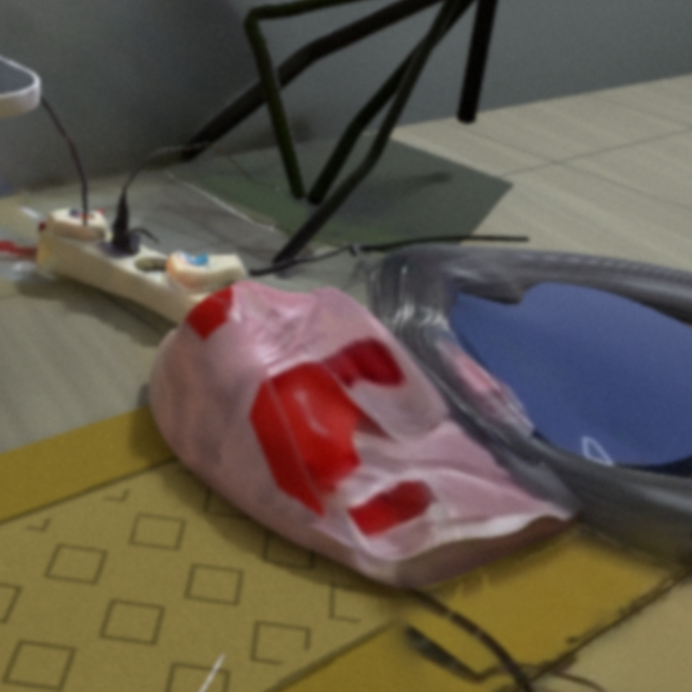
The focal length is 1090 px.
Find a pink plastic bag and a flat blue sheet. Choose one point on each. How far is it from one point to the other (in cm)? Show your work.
Pink plastic bag: pixel (445, 487), depth ≈ 70.7 cm
Flat blue sheet: pixel (564, 386), depth ≈ 85.1 cm
Gap across the image ≈ 13.5 cm
Depth gap = 85.1 - 70.7 = 14.4 cm
Total distance = sqrt(gap across the image^2 + depth gap^2) = sqrt(13.5^2 + 14.4^2) = 19.7 cm
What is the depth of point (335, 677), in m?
0.593
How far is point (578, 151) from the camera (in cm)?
160.0
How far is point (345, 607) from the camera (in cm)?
64.5
